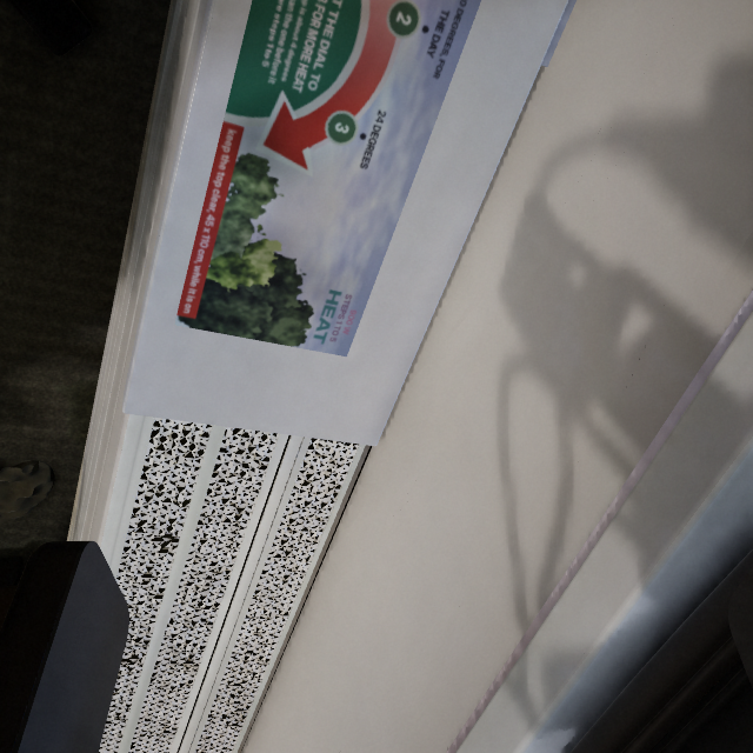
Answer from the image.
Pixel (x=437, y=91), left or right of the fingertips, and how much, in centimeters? 1.6 cm right
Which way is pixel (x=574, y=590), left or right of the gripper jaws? Right
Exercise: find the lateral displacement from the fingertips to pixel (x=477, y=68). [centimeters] 3.1 cm right
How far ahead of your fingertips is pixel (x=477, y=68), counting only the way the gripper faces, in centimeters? 20.1 cm
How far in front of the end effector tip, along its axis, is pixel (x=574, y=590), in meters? 0.031 m
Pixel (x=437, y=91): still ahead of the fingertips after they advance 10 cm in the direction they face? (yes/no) Yes
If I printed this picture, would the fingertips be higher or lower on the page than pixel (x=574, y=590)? Higher
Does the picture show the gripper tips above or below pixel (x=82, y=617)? Above
